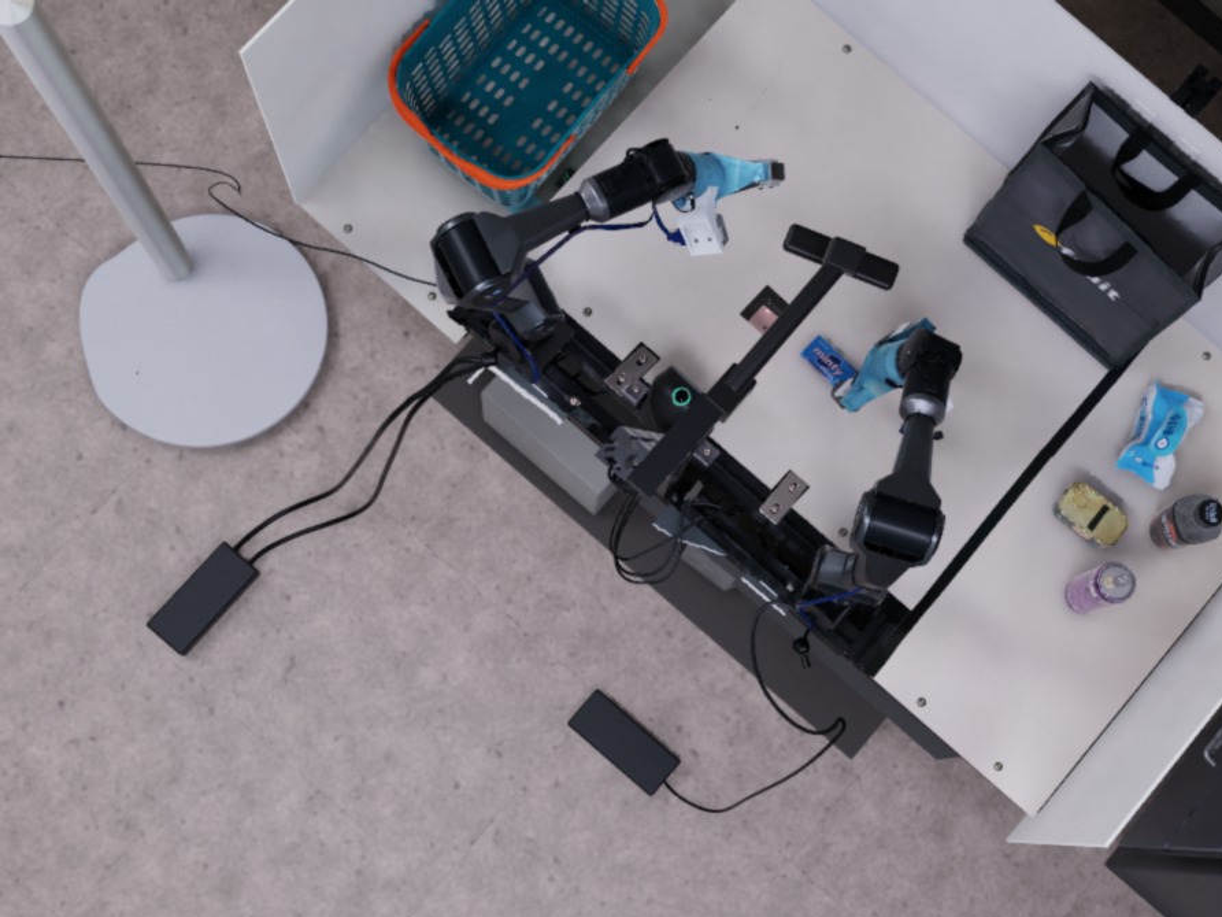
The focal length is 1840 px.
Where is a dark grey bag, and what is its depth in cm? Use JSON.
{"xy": [1081, 188], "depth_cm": 230.5}
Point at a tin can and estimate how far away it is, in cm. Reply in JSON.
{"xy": [1084, 500], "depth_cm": 259.8}
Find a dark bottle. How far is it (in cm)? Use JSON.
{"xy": [1181, 529], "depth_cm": 252.8}
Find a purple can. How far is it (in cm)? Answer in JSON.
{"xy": [1084, 588], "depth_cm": 252.6}
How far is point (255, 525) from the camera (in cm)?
332.6
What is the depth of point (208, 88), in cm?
344.4
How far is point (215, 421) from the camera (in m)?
3.301
